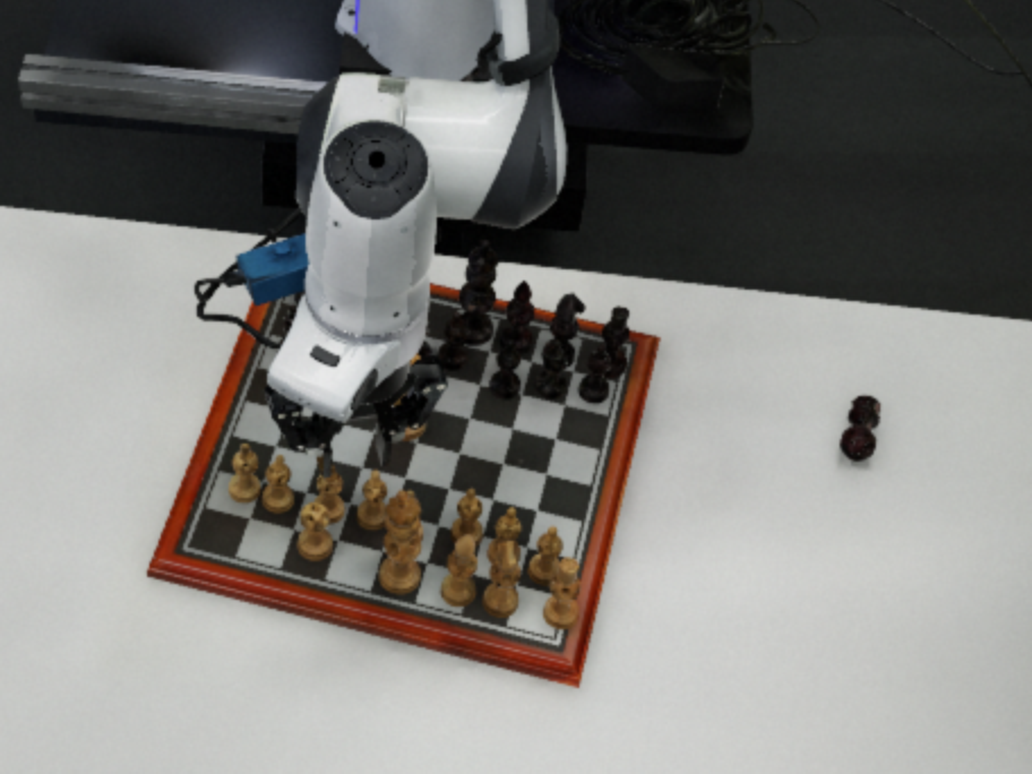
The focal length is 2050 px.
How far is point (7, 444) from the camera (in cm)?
180.1
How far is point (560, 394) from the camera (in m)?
1.834
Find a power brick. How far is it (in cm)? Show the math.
Location: (680, 93)
Edges: (627, 76), (724, 86)
Size in the image = sqrt((724 - 627)^2 + (86 - 76)^2) = 98 px
Physical size ≈ 9.6 cm
Depth = focal length * physical size / size in the image = 2050 * 9.6 / 98 = 200.8 cm
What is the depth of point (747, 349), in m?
1.905
